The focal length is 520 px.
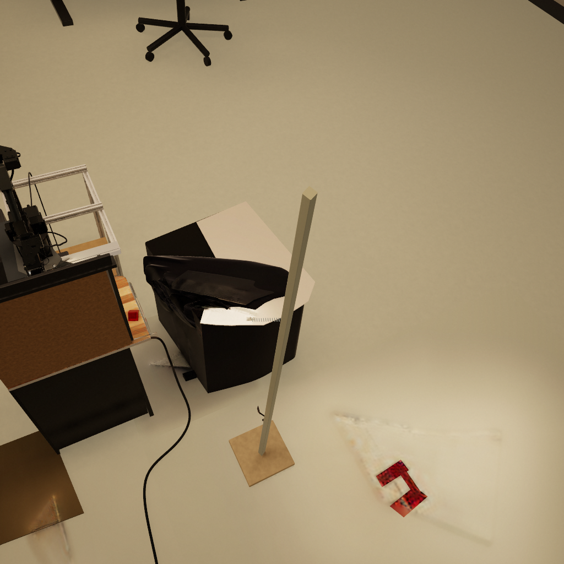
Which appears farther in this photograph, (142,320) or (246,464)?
(246,464)

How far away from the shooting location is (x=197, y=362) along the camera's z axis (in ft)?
6.279

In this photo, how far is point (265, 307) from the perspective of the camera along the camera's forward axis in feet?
5.479

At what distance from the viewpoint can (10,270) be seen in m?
1.576

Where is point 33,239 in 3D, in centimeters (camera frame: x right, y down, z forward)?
(-63.4, -10.8, 132.0)

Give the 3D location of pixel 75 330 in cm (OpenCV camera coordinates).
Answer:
(-53.0, 12.4, 132.7)

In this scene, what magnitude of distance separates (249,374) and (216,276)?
0.499 meters

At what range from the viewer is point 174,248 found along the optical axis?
1.786 meters

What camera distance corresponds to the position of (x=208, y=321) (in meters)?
1.619

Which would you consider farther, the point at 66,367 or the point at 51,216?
the point at 51,216

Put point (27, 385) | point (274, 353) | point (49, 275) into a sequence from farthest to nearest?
point (274, 353)
point (27, 385)
point (49, 275)

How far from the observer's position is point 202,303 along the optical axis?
5.378ft

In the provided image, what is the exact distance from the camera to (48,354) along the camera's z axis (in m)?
1.352

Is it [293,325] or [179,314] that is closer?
[179,314]

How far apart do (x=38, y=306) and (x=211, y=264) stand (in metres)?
0.631

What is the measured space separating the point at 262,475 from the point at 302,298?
2.130 ft

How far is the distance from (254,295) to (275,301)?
0.074 meters

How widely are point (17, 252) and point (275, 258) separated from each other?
82.3 cm

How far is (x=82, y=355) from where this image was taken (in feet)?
4.680

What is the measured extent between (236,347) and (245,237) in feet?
1.281

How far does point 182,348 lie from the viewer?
6.695 ft

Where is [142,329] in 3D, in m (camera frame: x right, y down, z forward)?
(-0.410, 0.141, 1.526)

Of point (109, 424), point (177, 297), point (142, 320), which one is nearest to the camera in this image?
point (142, 320)
